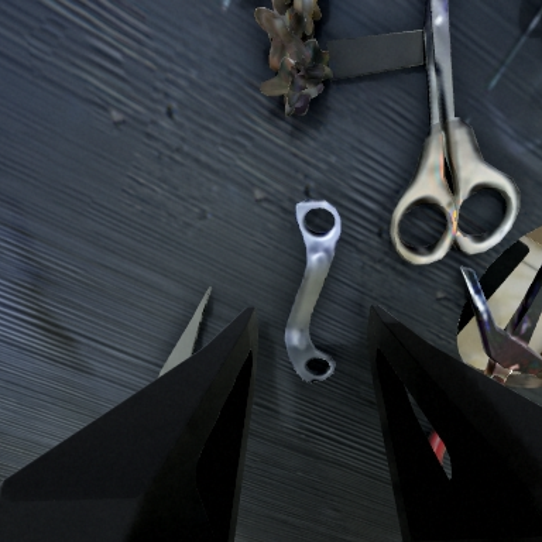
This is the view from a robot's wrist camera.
Q1. State the lateral offset of the dark grey rectangular strip with respect to the gripper tips.
A1. 18 mm to the right.

Q2. from the fingertips, is the cream handled scissors under 100 mm away
1) No
2) Yes
A2. 2)

Q3. Is the point at (363, 40) sitting left or right of the fingertips?
1) left
2) right
A3. 2)

Q4. In which direction and by how much should the end effector translate sideways to align with the point at (297, 290)?
A4. 6 mm to the left.

Q5. Are my finger tips less than 40 mm off from the point at (528, 328)?
1) Yes
2) No
A5. 2)

